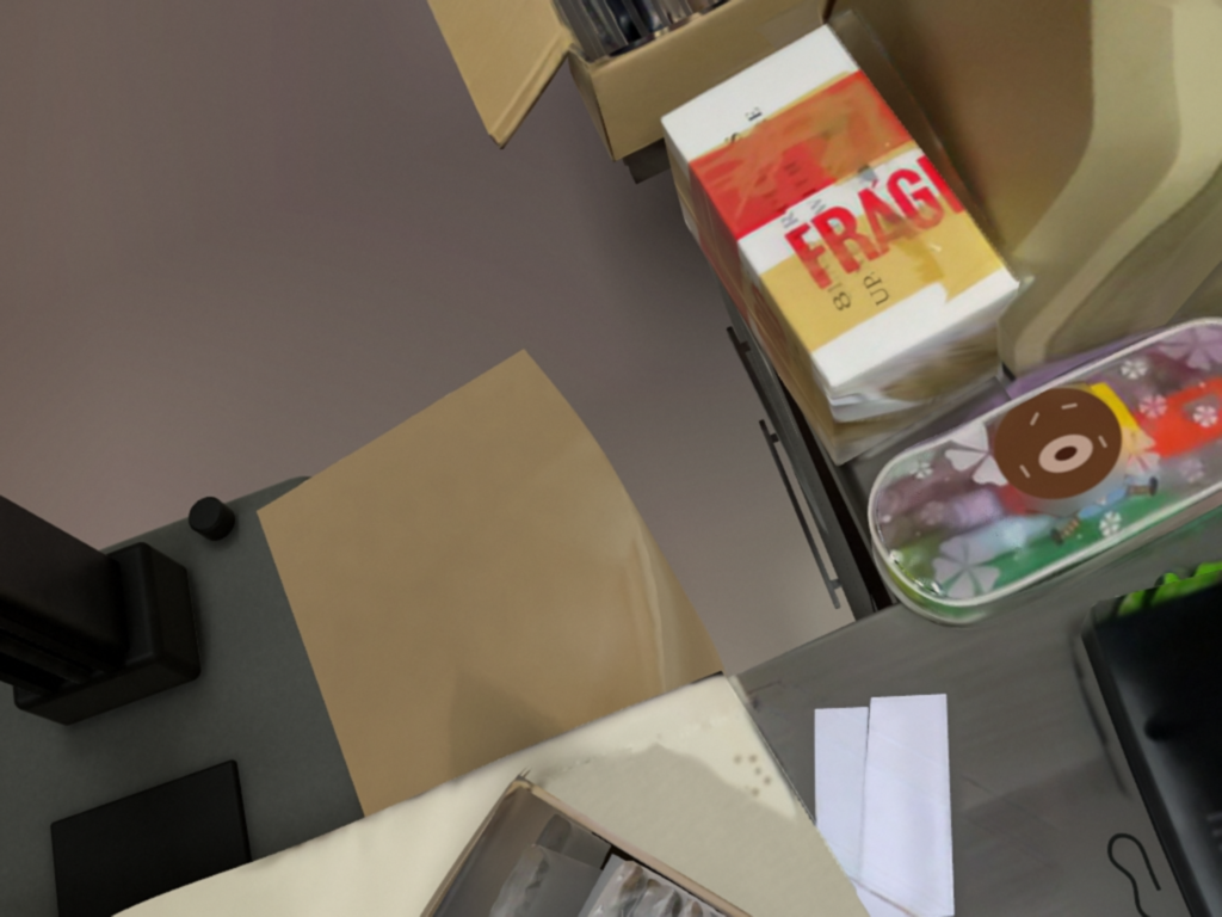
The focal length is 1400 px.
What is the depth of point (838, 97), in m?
0.693
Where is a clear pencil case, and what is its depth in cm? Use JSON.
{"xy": [1098, 455], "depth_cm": 65.5}
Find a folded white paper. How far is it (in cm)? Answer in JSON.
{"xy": [862, 823], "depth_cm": 66.1}
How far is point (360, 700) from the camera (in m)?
1.071
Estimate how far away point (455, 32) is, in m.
0.823
